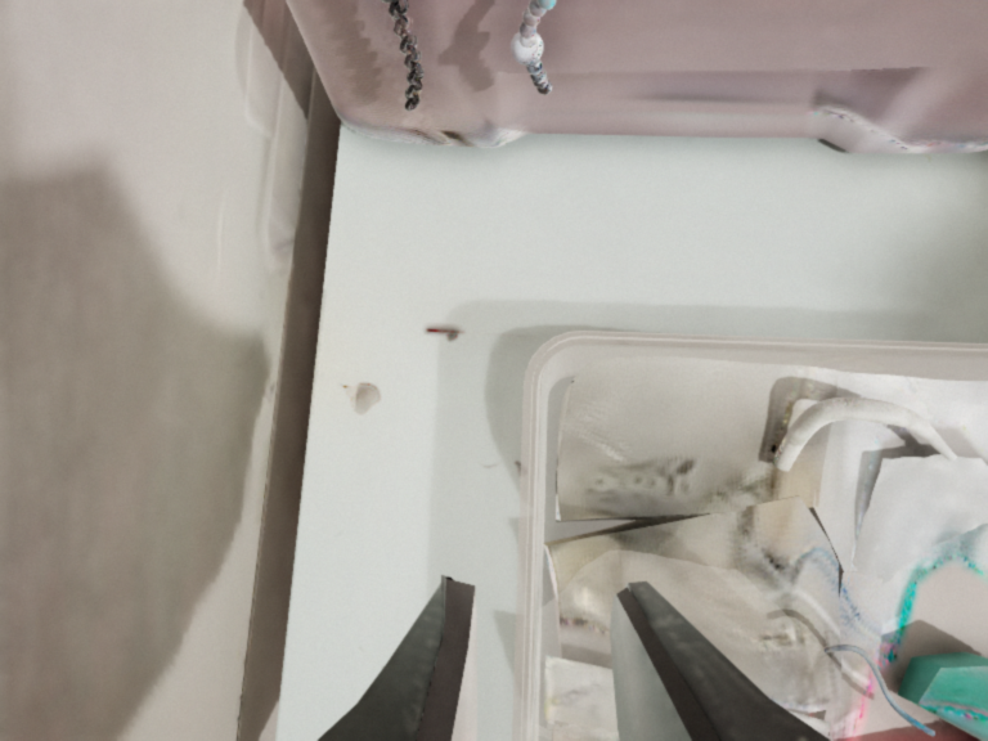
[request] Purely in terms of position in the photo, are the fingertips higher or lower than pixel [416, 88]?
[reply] lower
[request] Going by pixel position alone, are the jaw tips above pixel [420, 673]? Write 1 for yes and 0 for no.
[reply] 1
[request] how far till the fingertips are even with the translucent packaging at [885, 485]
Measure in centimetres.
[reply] 6.3 centimetres
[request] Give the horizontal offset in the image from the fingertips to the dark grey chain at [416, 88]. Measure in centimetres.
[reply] left 2.4 centimetres
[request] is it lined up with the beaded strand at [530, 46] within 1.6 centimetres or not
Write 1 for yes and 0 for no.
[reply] 0
